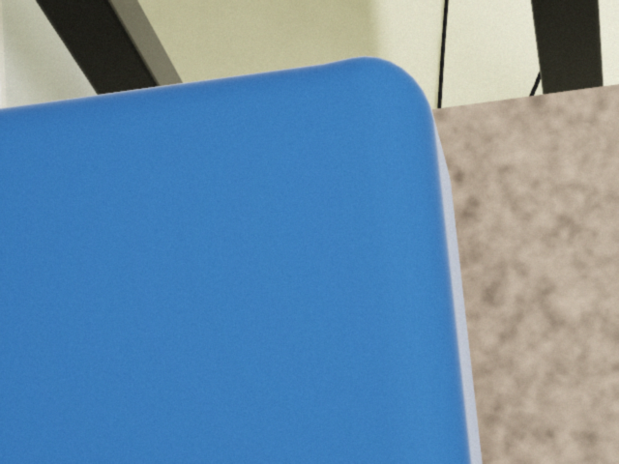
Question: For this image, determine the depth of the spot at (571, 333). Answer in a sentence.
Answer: Looking through the camera, the spot at (571, 333) is about 1120 millimetres away.

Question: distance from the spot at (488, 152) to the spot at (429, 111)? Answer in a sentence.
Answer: The segment joining the spot at (488, 152) and the spot at (429, 111) has a length of 137 millimetres.

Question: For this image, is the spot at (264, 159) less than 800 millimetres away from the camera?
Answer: No.

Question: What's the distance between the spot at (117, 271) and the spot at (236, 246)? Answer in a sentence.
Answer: Measured point to point, the spot at (117, 271) and the spot at (236, 246) are 57 millimetres apart.

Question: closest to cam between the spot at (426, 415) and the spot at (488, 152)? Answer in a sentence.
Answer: Between the spot at (426, 415) and the spot at (488, 152), the lens is nearest to the spot at (426, 415).

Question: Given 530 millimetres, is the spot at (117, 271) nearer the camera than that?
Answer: No.

